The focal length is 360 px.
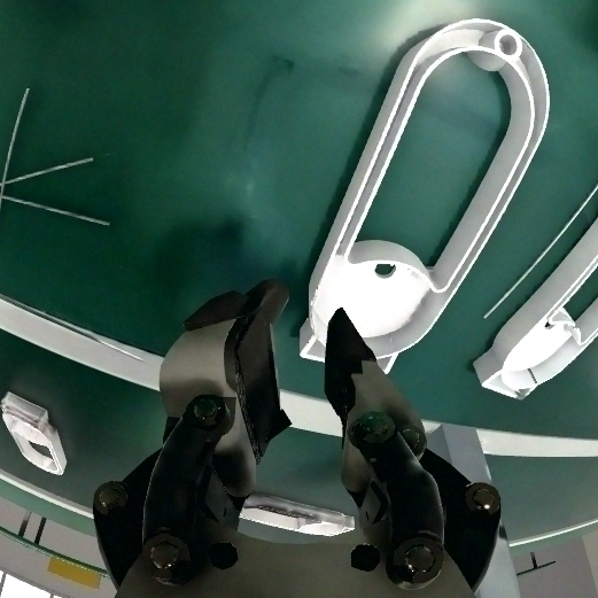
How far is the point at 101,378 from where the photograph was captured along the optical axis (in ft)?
0.79

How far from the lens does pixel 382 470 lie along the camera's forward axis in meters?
0.07

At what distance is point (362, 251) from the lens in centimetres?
15.1

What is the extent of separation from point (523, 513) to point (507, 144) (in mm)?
747

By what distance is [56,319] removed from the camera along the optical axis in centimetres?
19.0

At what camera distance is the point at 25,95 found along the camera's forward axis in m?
0.10

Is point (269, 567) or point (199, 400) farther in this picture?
point (199, 400)

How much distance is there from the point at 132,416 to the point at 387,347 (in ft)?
0.72

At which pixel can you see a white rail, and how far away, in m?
[100, 346], 0.201 m

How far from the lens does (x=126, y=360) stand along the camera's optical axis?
209mm

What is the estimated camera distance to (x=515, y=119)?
0.12m

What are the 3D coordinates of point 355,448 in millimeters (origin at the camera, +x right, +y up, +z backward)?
(13, -35, -79)

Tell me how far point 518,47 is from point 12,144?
0.22 m

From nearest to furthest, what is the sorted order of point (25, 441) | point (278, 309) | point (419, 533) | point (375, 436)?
point (419, 533) → point (375, 436) → point (278, 309) → point (25, 441)

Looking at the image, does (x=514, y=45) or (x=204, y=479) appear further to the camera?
(x=514, y=45)

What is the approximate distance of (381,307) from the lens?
177 millimetres

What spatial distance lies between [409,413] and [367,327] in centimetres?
9.9

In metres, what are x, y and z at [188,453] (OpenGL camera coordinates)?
(-0.022, -0.031, -0.064)
